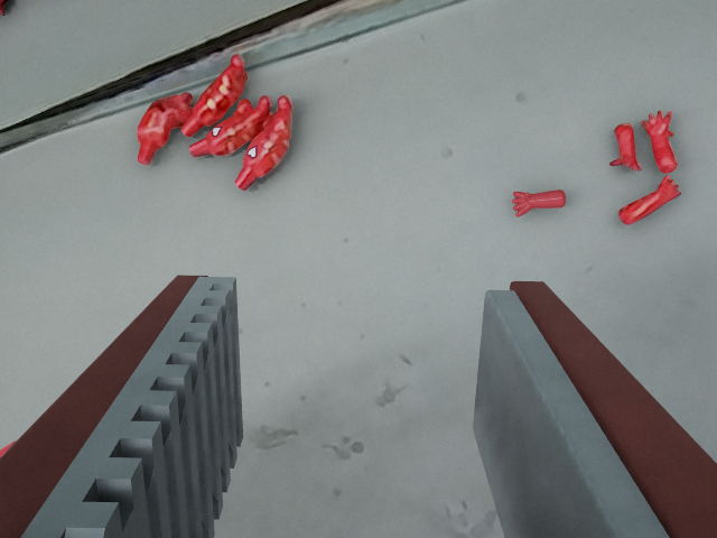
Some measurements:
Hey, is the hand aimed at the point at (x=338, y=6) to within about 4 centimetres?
no
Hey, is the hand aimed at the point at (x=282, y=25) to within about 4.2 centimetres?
no
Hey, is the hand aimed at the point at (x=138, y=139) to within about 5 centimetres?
no
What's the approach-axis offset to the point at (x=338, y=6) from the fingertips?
24.3 centimetres
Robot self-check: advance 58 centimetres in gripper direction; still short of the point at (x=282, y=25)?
no
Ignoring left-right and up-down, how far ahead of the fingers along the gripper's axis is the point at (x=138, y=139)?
23.4 centimetres
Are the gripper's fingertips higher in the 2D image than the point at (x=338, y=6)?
no
